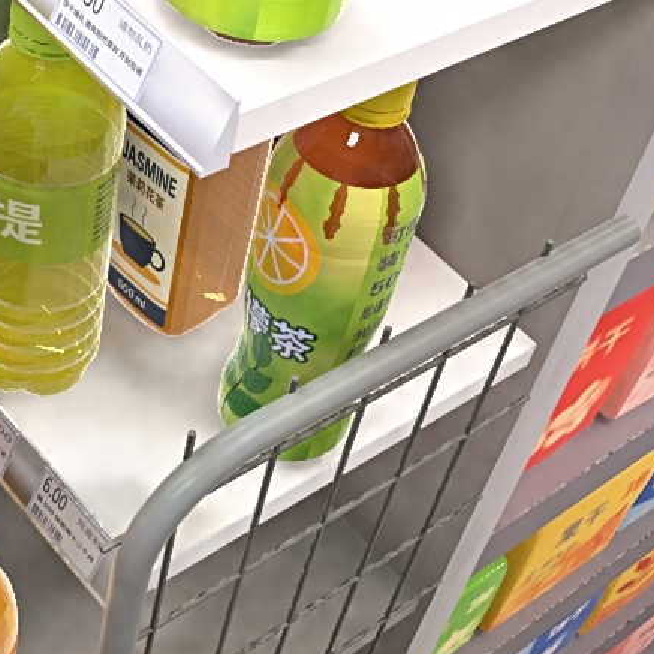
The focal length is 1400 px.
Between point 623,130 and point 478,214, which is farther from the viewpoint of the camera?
point 478,214

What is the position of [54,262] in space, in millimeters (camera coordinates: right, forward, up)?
(-114, 583, 27)

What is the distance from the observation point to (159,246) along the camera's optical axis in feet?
2.132

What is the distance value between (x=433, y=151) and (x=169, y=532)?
30.3 cm

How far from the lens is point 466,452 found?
2.713 ft

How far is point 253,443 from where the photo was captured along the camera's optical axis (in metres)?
0.535

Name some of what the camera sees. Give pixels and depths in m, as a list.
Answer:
- lime green bottle (32, 129): 0.537 m

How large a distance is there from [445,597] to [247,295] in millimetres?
402

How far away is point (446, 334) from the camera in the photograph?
597 mm

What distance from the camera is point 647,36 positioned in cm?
62.1

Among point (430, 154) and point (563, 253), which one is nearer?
point (563, 253)

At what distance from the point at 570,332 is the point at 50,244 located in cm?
29.9

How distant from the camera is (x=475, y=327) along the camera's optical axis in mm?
608

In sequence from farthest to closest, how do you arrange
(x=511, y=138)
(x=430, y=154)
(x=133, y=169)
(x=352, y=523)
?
(x=352, y=523)
(x=430, y=154)
(x=511, y=138)
(x=133, y=169)

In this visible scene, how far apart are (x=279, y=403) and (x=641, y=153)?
21.9 cm

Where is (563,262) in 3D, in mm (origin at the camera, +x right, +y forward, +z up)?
(108, 642, 29)

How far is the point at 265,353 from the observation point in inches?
23.98

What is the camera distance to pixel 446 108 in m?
0.732
